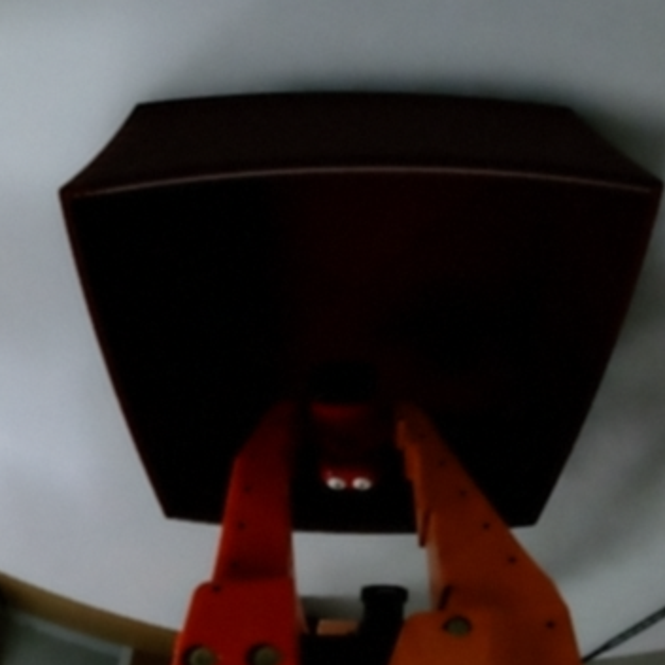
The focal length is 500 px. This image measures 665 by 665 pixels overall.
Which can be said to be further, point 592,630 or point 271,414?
point 592,630

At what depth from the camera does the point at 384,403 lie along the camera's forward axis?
0.183m

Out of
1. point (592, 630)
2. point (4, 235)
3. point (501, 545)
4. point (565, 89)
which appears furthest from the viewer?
point (592, 630)

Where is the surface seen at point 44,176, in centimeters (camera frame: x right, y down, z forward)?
(-9.1, -4.8, 13.5)

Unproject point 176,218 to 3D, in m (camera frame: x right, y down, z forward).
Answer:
(-0.046, -0.034, 0.142)

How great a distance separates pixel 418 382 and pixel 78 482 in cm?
17.9

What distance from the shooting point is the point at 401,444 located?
0.131 metres

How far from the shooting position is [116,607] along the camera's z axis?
0.332 meters

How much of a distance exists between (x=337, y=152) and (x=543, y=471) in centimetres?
10.9

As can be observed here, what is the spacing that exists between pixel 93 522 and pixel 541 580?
0.252 metres

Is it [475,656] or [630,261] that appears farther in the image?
[630,261]

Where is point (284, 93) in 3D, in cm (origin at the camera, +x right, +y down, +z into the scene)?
(-1.3, -6.2, 12.0)

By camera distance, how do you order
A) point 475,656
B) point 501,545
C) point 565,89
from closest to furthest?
point 475,656, point 501,545, point 565,89

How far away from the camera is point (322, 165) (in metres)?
0.081

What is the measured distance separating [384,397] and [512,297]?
0.193 feet

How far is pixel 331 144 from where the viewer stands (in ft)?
0.287

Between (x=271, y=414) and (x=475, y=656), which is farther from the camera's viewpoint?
(x=271, y=414)

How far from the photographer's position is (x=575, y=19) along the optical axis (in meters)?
0.104

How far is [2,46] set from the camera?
109mm

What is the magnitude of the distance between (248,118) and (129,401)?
74 mm

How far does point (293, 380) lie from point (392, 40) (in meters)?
0.115

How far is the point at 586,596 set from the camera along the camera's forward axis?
0.305 metres

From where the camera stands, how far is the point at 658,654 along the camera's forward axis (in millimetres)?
830
